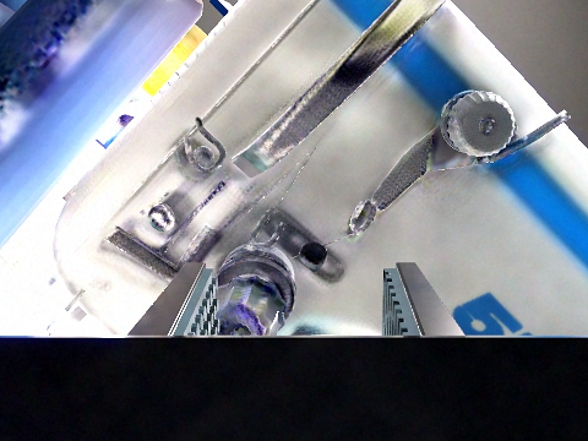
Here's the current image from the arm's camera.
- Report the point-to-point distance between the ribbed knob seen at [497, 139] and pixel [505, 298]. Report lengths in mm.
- Approximately 58 millimetres.
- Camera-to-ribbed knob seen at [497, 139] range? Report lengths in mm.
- Approximately 170 millimetres.
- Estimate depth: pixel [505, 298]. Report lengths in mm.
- Approximately 203 millimetres.
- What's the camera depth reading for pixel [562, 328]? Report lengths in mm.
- Approximately 204 millimetres.
